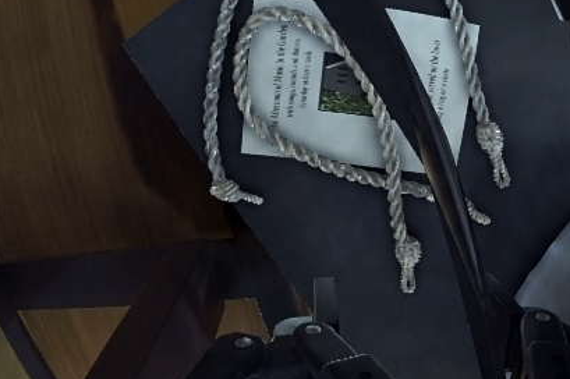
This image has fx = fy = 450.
**Question:** how far to strafe and how far to raise or lower to aim at the point at <198, 77>
**Answer:** To face the point at <198, 77> head-on, the hand should translate 12.4 centimeters left and 9.0 centimeters up.

**Question:** As viewed from the wrist camera, by how much is the white rope at pixel <395, 186> above or below the gripper's line?
**Answer:** The gripper's vertical error to the white rope at pixel <395, 186>, expressed in its own frame, is 0.4 centimeters up.

**Question:** how far do the fingers have to go forward to get to the point at <198, 77>
**Answer:** The point at <198, 77> lies ahead of the gripper tips, along the gripper axis, by 20.5 centimeters.

**Question:** The white rope at pixel <395, 186>: how far in front of the fingers, along the direction the hand points?
**Answer:** Ignoring sideways offset, the white rope at pixel <395, 186> is ahead of the fingertips along the gripper's axis by 19.1 centimeters.

**Question:** How far to go forward till I'm level with the point at <322, 35>?
**Answer:** Depth-wise, along the approach, the point at <322, 35> lies in front of the fingers by 18.4 centimeters.

**Question:** need to line up on the point at <322, 35>, how much each way
**Answer:** Aligning the claw with the point at <322, 35> in the gripper frame takes 2.6 centimeters left and 11.8 centimeters up.

